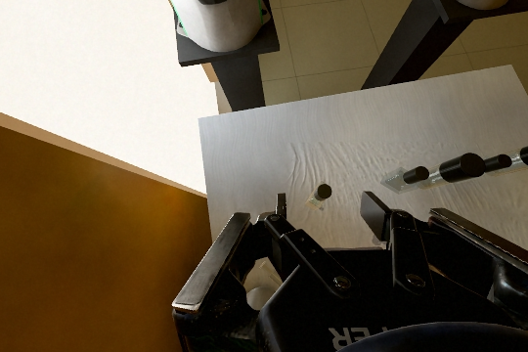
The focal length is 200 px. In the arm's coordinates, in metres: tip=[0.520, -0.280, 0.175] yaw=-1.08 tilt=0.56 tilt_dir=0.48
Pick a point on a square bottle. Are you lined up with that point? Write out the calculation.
Square bottle: pixel (396, 179)
Where the gripper would land: (303, 211)
Gap right in the image ≈ 0.134 m
Gap up in the image ≈ 0.042 m
Image right, in the arm's axes = (cos(yaw), sin(yaw)) = (cos(-1.08), sin(-1.08)) = (0.471, -0.882)
Image up, in the arm's axes = (-sin(yaw), cos(yaw)) = (0.882, 0.471)
Move = gap right × image right + gap up × image up = 0.134 × (0.471, -0.882) + 0.042 × (0.882, 0.471) = (0.100, -0.098) m
Target = tip + move = (0.520, -0.280) + (0.100, -0.098) = (0.620, -0.378) m
Distance to move = √(0.100² + (-0.098)²) = 0.140 m
Lined up (within 0.02 m)? 0.140 ≥ 0.02, so no
